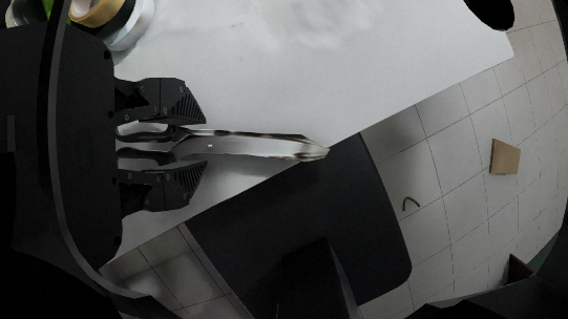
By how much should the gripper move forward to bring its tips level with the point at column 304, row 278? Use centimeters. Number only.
27.8
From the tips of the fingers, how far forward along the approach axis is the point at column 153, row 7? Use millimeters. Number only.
13
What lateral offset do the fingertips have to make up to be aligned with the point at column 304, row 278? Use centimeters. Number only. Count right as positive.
11.9
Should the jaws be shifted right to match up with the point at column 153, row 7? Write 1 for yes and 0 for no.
0
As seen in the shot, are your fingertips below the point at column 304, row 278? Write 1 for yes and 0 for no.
0
